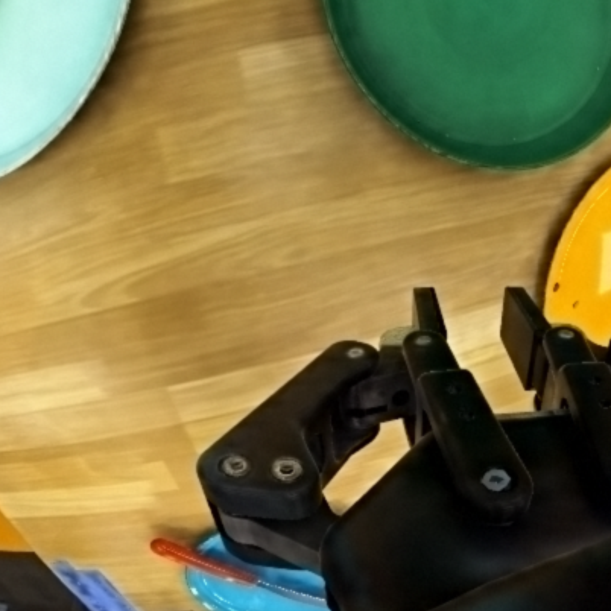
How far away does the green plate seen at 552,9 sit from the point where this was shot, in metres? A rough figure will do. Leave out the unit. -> 0.19
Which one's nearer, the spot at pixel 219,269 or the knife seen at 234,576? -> spot at pixel 219,269
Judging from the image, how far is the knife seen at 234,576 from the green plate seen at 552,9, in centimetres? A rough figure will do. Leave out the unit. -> 42
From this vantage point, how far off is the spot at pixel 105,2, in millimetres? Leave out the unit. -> 175
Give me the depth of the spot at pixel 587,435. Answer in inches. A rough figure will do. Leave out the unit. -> 3
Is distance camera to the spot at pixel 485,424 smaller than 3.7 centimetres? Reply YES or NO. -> NO
